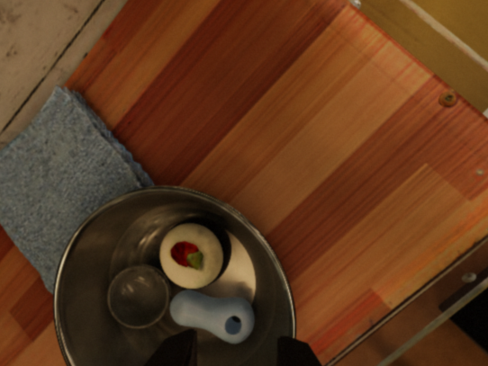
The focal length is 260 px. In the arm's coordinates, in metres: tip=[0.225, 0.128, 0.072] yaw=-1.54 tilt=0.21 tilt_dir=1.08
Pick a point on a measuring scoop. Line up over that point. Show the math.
Measuring scoop: pixel (136, 290)
Going straight down, the gripper lands at: (255, 288)
Gap right in the image: about -0.074 m
Gap up in the image: about -0.005 m
Image right, in the arm's axes = (cos(yaw), sin(yaw)) = (cos(-1.54), sin(-1.54)) = (0.031, -1.000)
Image up, in the arm's axes = (-sin(yaw), cos(yaw)) = (1.000, 0.031)
Move = gap right * image right + gap up * image up = -0.074 * (0.031, -1.000) + (-0.005) * (1.000, 0.031) = (-0.007, 0.074) m
Target = tip + move = (0.225, 0.128) + (-0.007, 0.074) = (0.218, 0.202) m
Length of the move = sqrt((-0.007)^2 + 0.074^2) = 0.074 m
Lined up before the move (within 0.02 m)? 0.074 >= 0.02, so no
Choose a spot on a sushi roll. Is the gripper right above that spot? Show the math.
Sushi roll: pixel (187, 254)
Going straight down, the gripper lands at: (255, 288)
Gap right in the image: about -0.030 m
Gap up in the image: about 0.028 m
Image right, in the arm's axes = (cos(yaw), sin(yaw)) = (cos(-1.54), sin(-1.54)) = (0.031, -1.000)
Image up, in the arm's axes = (-sin(yaw), cos(yaw)) = (1.000, 0.031)
Move = gap right * image right + gap up * image up = -0.030 * (0.031, -1.000) + 0.028 * (1.000, 0.031) = (0.027, 0.031) m
Target = tip + move = (0.225, 0.128) + (0.027, 0.031) = (0.252, 0.159) m
Length of the move = sqrt(0.027^2 + 0.031^2) = 0.041 m
Lined up (within 0.02 m)? 0.041 >= 0.02, so no
